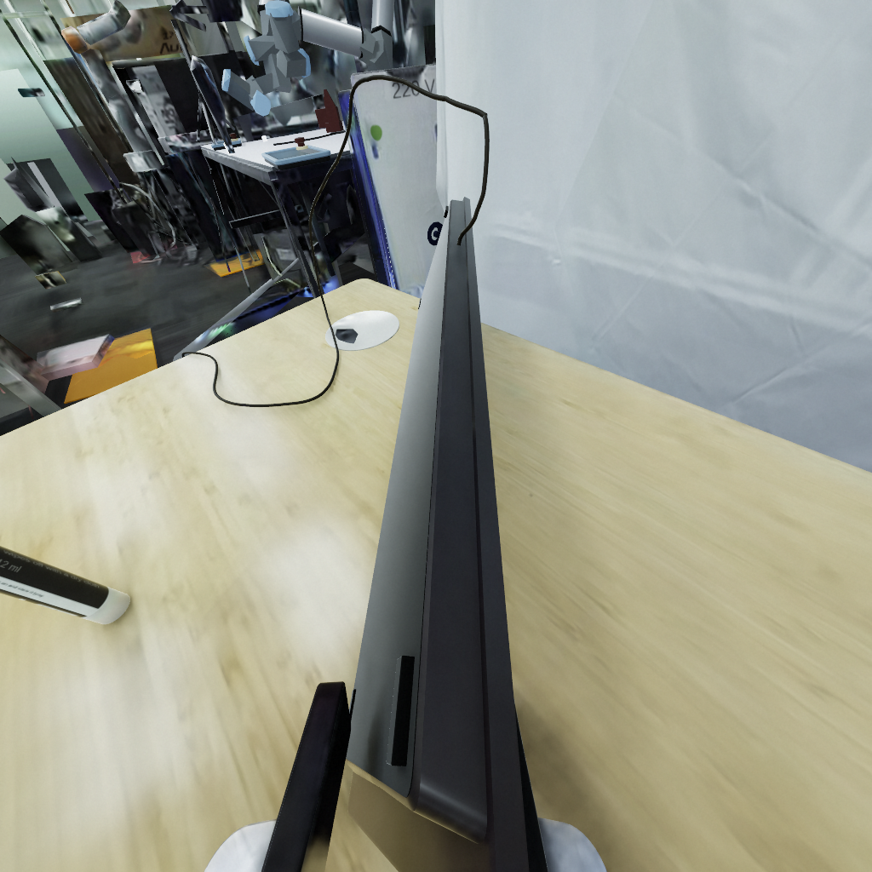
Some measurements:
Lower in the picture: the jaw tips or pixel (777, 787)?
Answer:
pixel (777, 787)
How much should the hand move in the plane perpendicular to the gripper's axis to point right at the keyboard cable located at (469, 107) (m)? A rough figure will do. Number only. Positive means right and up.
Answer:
[0.03, 0.23]
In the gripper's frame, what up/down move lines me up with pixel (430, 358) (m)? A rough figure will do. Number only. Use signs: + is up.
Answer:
0.08
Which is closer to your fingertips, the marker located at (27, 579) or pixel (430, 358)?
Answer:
pixel (430, 358)
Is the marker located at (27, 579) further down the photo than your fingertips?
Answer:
no
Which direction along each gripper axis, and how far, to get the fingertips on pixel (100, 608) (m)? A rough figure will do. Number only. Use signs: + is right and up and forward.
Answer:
[-0.19, -0.06, 0.08]
